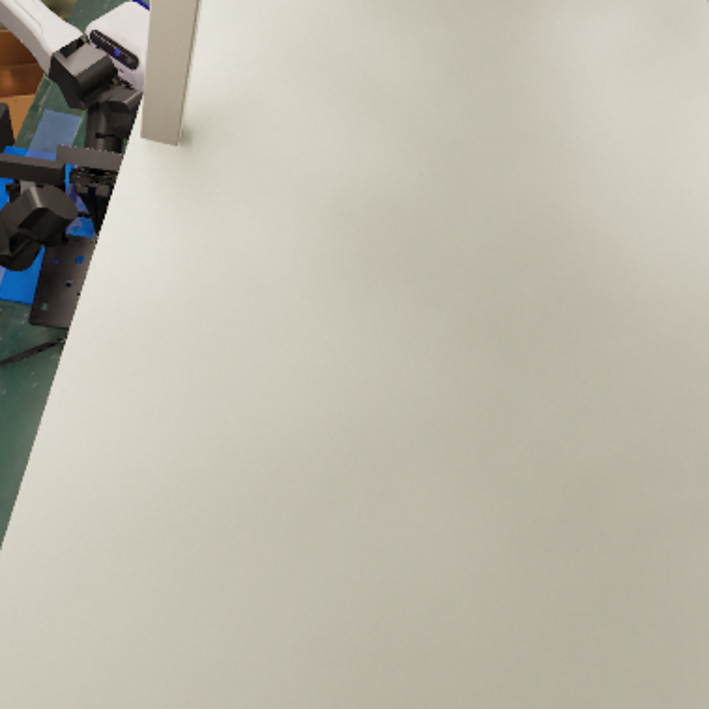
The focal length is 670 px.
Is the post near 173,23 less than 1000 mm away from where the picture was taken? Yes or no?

Yes.

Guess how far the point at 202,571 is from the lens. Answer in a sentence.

Its depth is about 524 mm.

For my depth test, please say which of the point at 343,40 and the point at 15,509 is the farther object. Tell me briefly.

the point at 343,40

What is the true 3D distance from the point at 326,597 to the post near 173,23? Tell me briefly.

494 mm or so.

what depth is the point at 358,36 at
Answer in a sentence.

That's 849 mm.

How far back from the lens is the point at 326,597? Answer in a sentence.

I'd estimate 548 mm.

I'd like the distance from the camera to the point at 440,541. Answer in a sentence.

Its depth is about 599 mm.

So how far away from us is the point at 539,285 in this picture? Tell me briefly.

Close to 758 mm.

